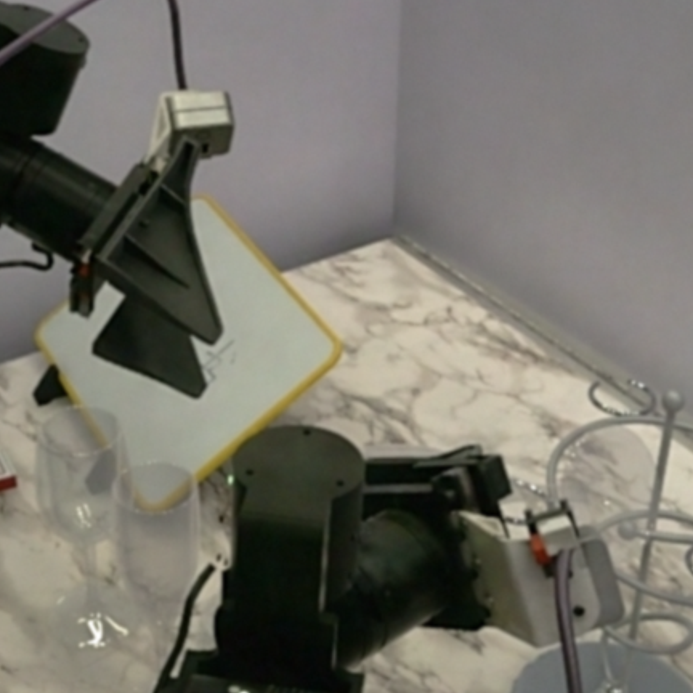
Question: What depth does the camera see pixel <656, 101> at in meters?
Answer: The camera is separated from pixel <656, 101> by 1.31 m.

Question: What's the range from the camera to the clear wine glass at <153, 546> in meters?
Answer: The distance from the camera to the clear wine glass at <153, 546> is 0.94 m.

Question: Pixel <7, 419> vs pixel <117, 243>, which is nearer the lens?
Answer: Of pixel <7, 419> and pixel <117, 243>, the camera is closer to pixel <117, 243>.

Question: Tell which is farther away: pixel <207, 461> or pixel <482, 71>.
Answer: Between pixel <207, 461> and pixel <482, 71>, the more distant from the lens is pixel <482, 71>.

Question: the depth at pixel <615, 313> in meters?
Answer: Pixel <615, 313> is at a depth of 1.44 m.

Question: Camera distance of pixel <392, 297> in meters?
Answer: Pixel <392, 297> has a depth from the camera of 1.55 m.

